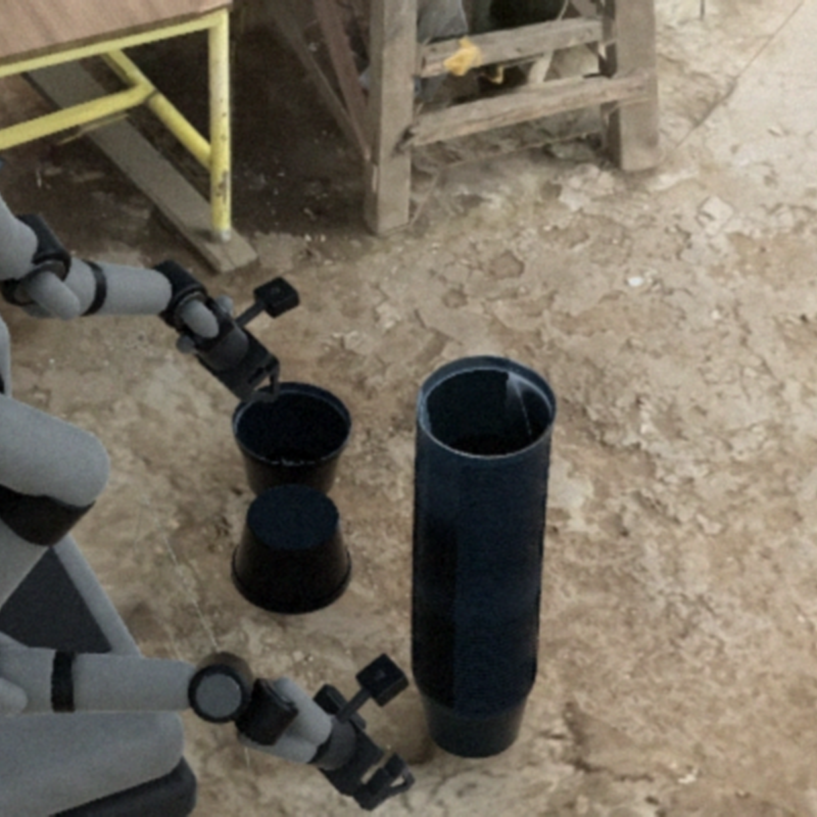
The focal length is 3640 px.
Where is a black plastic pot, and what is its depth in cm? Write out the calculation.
Position in the image: (270, 564)
Edges: (291, 484), (291, 614)
Size in the image = 614 - 484 = 130 px
Physical size ~ 15.6 cm
Depth = focal length * physical size / size in the image = 3640 * 15.6 / 130 = 436.8 cm
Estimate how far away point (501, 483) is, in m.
3.808
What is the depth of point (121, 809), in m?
3.954
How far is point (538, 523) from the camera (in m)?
3.912
